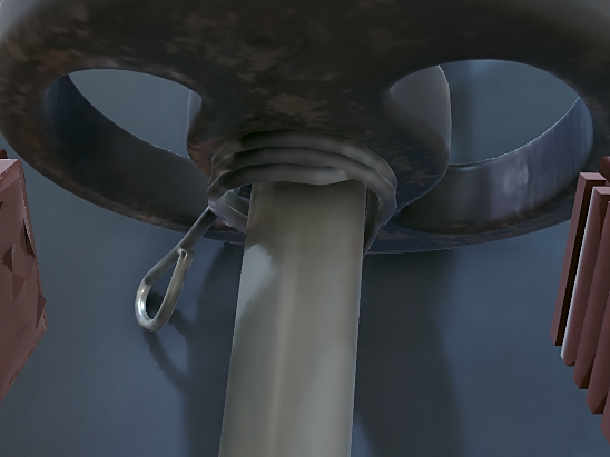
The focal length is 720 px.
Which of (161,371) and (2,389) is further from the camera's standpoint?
(161,371)

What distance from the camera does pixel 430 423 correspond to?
223mm

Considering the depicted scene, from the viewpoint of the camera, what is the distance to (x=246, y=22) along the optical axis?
0.375 ft

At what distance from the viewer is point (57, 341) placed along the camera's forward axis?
231mm

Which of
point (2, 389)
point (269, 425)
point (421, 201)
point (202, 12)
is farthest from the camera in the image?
point (421, 201)

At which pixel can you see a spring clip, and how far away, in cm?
(341, 165), 14.8 cm

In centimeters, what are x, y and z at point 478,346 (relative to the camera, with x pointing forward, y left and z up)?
(23.2, -5.6, -3.8)

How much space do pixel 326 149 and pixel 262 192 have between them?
0.019 metres

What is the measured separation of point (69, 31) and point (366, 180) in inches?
2.57

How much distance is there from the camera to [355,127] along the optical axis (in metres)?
0.147

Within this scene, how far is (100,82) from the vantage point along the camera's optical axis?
0.869 feet

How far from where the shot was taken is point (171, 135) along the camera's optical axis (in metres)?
0.258

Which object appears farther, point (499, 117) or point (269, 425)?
point (499, 117)

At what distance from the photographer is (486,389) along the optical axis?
22.7 cm

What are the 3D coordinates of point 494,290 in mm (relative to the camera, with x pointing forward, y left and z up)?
(238, -63, -21)

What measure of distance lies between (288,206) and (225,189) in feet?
0.046

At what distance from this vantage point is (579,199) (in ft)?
0.245
